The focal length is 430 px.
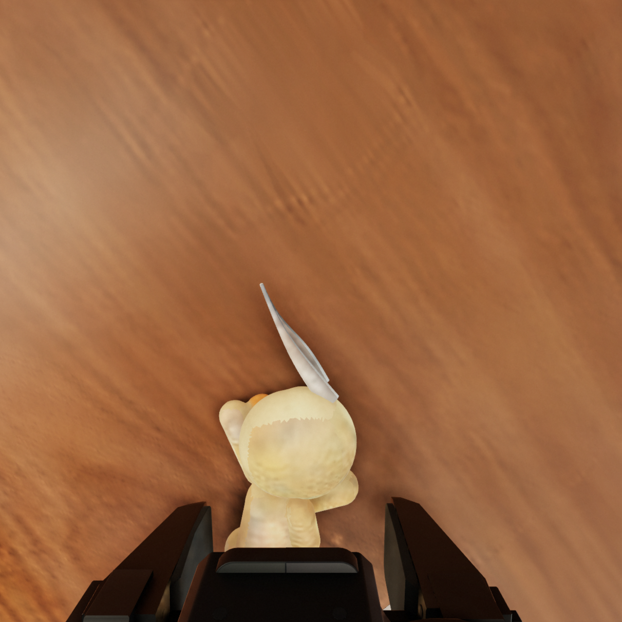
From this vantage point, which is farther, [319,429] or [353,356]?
[353,356]

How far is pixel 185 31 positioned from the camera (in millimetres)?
121

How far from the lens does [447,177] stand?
129mm

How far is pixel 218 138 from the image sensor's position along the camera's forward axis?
0.413ft

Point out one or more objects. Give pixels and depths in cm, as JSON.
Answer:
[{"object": "yellow plush doll", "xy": [292, 485], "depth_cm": 11.0}]

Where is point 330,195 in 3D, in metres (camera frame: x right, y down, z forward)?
(0.006, -0.034, 0.129)

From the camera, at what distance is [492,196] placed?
13.0 centimetres

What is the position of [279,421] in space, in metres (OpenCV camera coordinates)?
(-0.008, 0.028, 0.111)

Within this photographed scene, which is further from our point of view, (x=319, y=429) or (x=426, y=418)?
(x=426, y=418)

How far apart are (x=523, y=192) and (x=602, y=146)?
1.03 inches

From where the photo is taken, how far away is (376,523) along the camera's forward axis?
14.5 centimetres

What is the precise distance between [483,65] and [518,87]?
0.47 inches

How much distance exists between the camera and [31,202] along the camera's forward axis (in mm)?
127

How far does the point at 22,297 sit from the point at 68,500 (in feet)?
0.221

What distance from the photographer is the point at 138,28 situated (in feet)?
0.397

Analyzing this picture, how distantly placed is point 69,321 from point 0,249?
0.029 metres

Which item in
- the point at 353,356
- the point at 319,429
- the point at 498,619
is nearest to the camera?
the point at 498,619

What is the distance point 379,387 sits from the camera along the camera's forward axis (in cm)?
13.8
